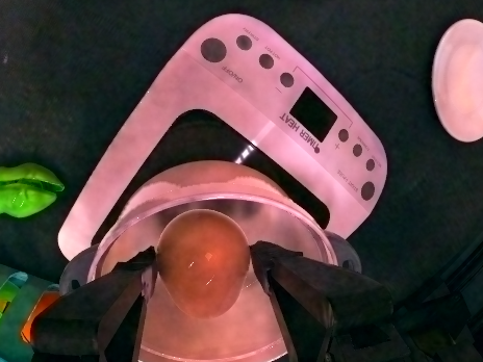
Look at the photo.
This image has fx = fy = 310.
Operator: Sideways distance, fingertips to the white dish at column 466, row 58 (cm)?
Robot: right by 20.7 centimetres
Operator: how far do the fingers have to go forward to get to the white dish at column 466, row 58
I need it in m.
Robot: 0.055 metres
